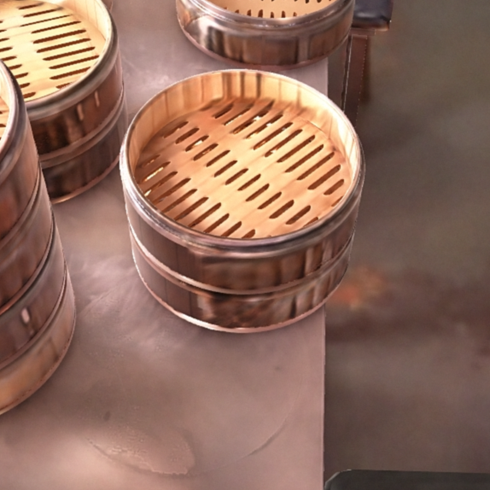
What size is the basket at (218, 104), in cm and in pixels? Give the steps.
Physical span ≈ 20.2 cm
Edges: (122, 181), (363, 181)
Span in the image = 363 - 122 = 241 px
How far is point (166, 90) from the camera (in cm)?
80.5
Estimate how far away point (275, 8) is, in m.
1.043
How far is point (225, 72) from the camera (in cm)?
82.7
